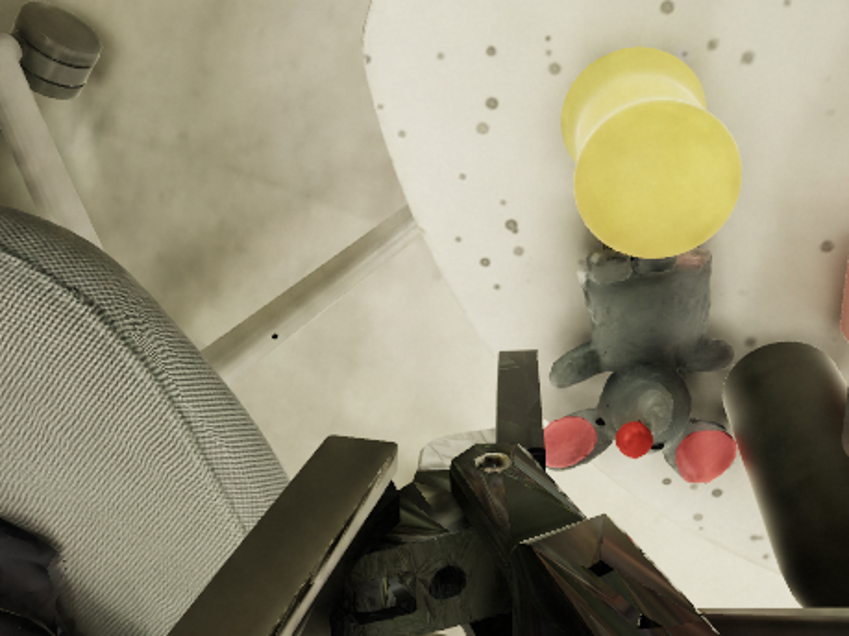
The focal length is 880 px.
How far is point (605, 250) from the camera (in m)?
0.206
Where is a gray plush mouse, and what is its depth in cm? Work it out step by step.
Pixel: (655, 331)
Endpoints: (564, 354), (727, 367)
Size in pixels = √((727 − 564)² + (367 − 354)²) = 164 px
Physical size ≈ 4.4 cm
Depth = focal length × physical size ÷ size in pixels = 880 × 4.4 ÷ 164 = 23.6 cm
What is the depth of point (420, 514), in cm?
11.8
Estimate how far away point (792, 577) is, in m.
0.185
